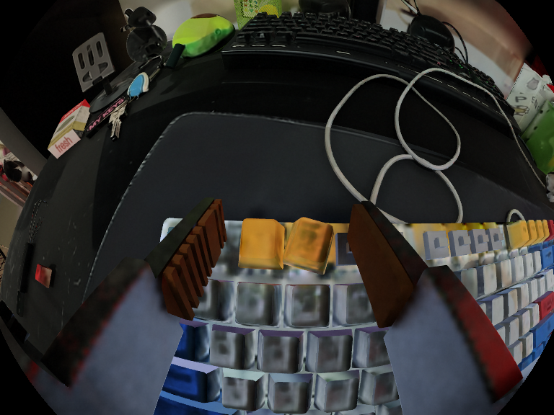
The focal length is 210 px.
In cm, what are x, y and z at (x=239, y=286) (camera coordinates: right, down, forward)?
(-1.3, 2.6, 6.5)

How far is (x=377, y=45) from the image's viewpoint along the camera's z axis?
16.2cm

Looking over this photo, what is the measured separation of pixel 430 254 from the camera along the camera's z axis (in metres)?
0.07

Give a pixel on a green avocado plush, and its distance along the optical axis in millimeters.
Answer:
(199, 29), 202 millimeters

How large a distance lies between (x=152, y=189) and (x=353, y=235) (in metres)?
0.13

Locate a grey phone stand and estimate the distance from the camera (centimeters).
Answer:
(95, 68), 16.2 centimeters

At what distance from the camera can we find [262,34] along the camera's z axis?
176mm

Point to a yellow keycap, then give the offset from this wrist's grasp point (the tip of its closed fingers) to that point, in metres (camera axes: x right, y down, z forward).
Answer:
(254, 252), offset (-0.011, 0.011, -0.001)

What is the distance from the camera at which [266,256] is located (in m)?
0.07

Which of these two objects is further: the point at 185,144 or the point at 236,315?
the point at 185,144

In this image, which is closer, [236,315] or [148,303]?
[148,303]

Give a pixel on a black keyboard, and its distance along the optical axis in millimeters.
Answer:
(368, 57), 172 millimeters

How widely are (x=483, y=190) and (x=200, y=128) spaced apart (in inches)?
9.72

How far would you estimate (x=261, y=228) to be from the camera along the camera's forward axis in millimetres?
72

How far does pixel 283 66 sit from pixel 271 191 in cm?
16.5

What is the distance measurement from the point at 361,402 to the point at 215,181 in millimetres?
139

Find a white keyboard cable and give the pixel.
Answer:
(377, 185)

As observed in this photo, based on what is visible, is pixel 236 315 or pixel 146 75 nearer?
pixel 236 315

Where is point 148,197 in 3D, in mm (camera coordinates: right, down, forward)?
(-87, -7, 123)

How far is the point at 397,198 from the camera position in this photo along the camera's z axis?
116 millimetres

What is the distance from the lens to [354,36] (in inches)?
6.72

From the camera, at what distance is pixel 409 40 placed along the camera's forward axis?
182 mm
